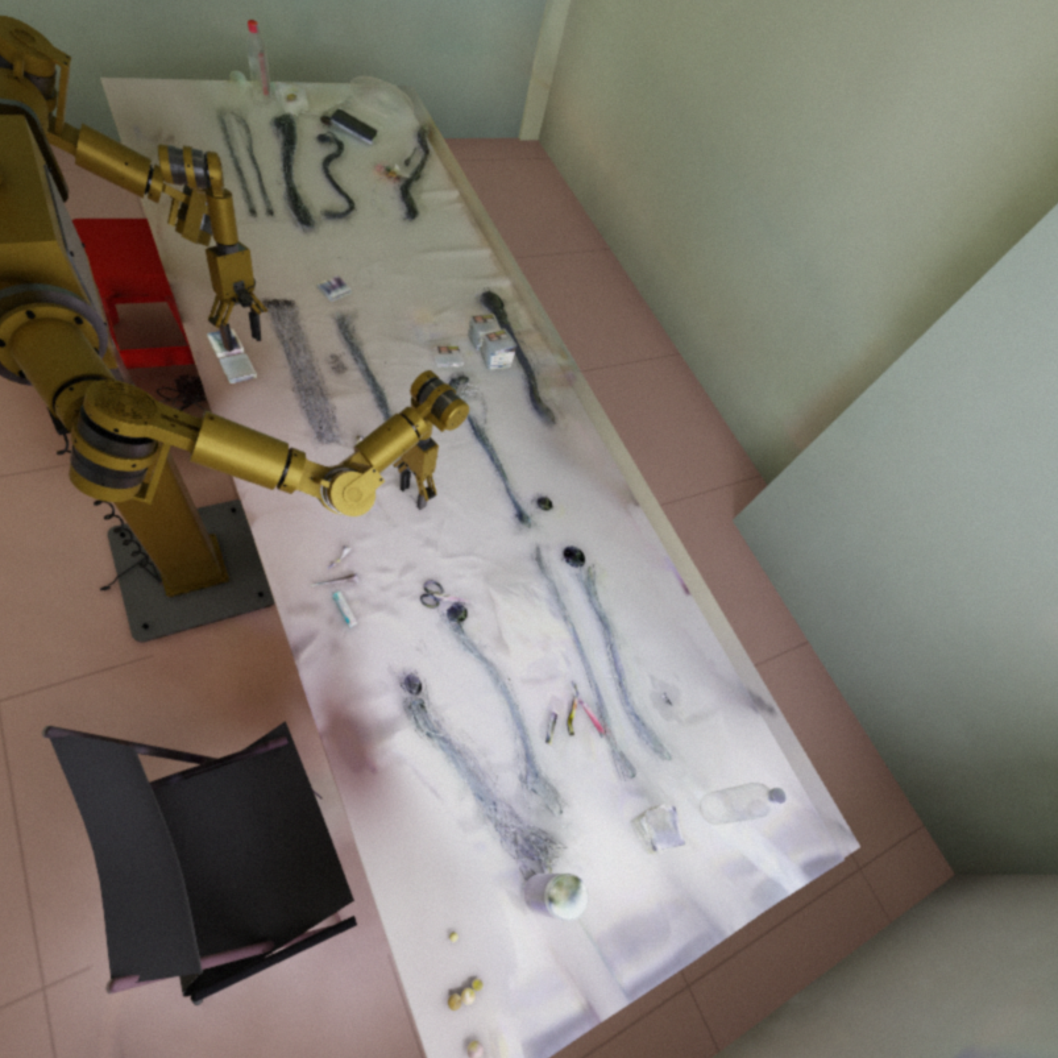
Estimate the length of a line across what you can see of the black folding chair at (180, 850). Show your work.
Actual span ≈ 50.0 cm
Endpoints: (97, 872), (322, 815)
Span in the image = √((322 - 97)² + (872 - 815)²) = 232 px
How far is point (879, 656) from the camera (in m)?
2.221
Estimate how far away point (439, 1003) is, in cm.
105.9
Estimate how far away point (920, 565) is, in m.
1.980
